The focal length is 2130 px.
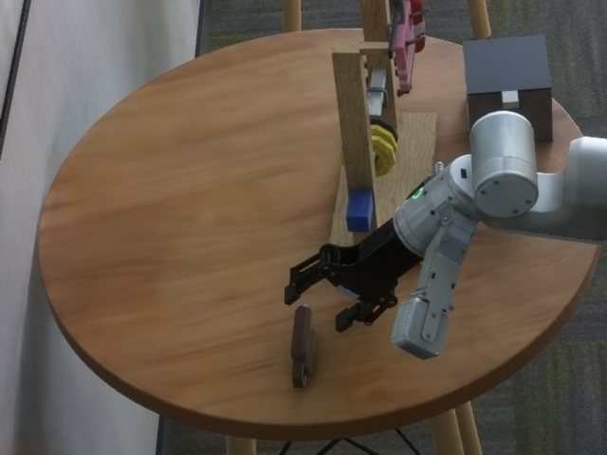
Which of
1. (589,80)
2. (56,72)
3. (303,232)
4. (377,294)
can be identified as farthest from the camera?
(589,80)

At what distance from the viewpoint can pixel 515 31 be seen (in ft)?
11.906

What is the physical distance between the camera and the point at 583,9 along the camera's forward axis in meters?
3.654

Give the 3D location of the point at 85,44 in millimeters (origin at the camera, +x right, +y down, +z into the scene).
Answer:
(-267, -225, 2609)

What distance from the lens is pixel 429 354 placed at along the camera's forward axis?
6.185ft

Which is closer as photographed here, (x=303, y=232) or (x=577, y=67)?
(x=303, y=232)

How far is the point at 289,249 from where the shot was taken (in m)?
2.204

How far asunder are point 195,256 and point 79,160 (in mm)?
211

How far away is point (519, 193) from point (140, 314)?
1.546 ft

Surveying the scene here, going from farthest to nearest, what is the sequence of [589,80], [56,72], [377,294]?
[589,80] → [56,72] → [377,294]

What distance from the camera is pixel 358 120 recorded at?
2.044 meters

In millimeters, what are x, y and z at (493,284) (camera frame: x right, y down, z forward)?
(191, 58, 2139)

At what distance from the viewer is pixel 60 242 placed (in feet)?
7.372

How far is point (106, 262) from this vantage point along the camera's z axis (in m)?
2.218

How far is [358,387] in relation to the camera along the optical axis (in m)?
2.059

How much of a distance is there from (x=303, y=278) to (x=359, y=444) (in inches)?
14.98

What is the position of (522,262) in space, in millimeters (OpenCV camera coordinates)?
(221, 35, 2158)

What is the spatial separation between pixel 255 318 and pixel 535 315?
279 mm

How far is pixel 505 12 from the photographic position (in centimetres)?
366.8

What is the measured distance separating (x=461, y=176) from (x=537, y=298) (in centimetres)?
25.3

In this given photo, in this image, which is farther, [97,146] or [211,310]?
[97,146]

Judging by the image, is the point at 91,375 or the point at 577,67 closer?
the point at 91,375

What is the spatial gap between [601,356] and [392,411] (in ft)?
3.623
